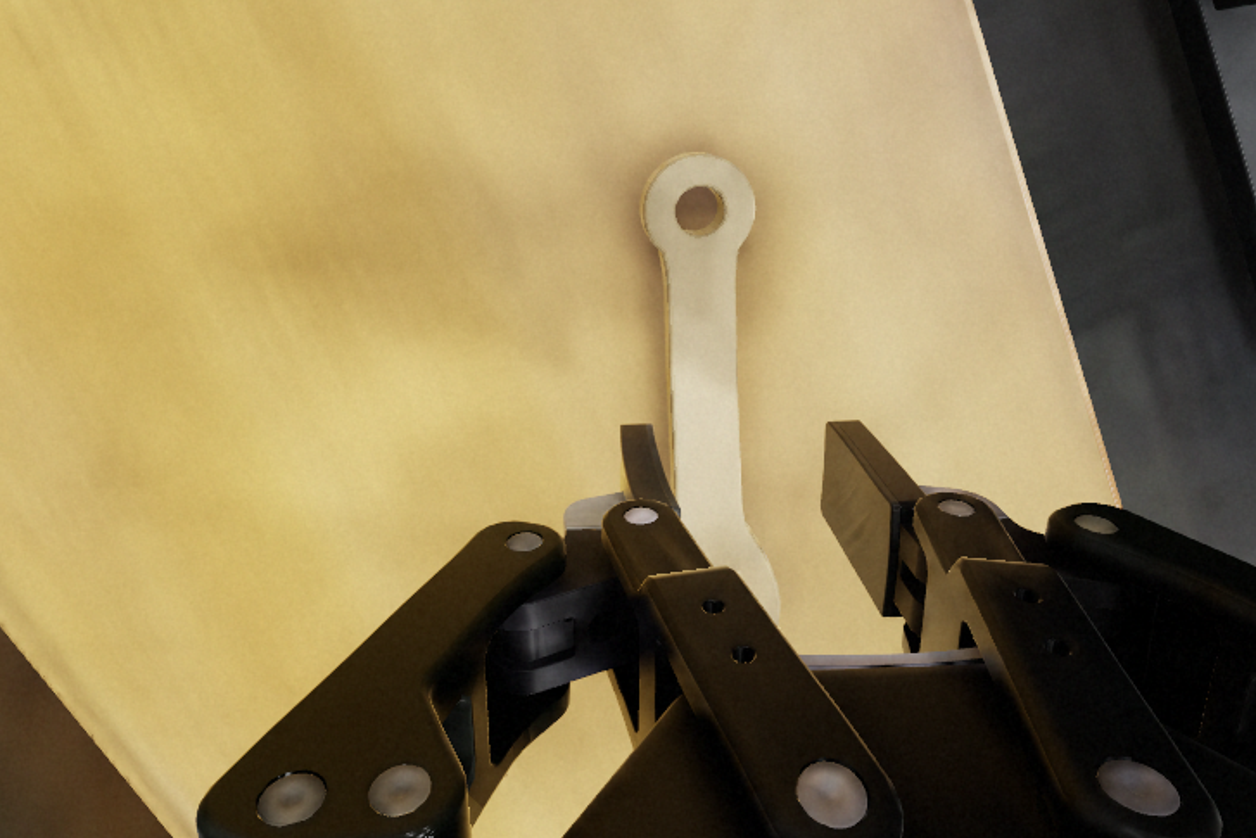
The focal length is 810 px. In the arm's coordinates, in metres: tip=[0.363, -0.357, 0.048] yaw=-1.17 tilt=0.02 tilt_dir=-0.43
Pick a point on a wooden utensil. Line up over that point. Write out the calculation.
Wooden utensil: at (700, 393)
Where the gripper would land: (701, 397)
Error right in the image ≈ -0.001 m
Error up in the image ≈ 0.001 m
Image right, in the arm's axes = (cos(yaw), sin(yaw)) = (cos(-1.17), sin(-1.17)) = (0.390, -0.921)
Image up, in the arm's axes = (-sin(yaw), cos(yaw)) = (0.921, 0.390)
Move = error right × image right + error up × image up = -0.001 × (0.390, -0.921) + 0.001 × (0.921, 0.390) = (0.001, 0.001) m
Goal = tip + move = (0.363, -0.357) + (0.001, 0.001) = (0.364, -0.356) m
Distance to move = √(0.001² + 0.001²) = 0.001 m
Lined up already (within 0.02 m)? 0.001 < 0.02, so yes
